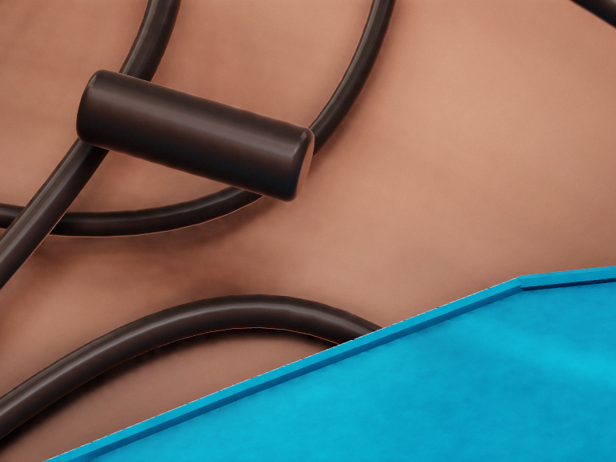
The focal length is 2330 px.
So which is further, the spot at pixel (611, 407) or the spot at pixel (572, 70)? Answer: the spot at pixel (572, 70)
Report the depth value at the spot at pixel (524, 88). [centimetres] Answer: 47.4 cm
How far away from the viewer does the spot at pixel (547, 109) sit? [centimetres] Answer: 47.2 cm
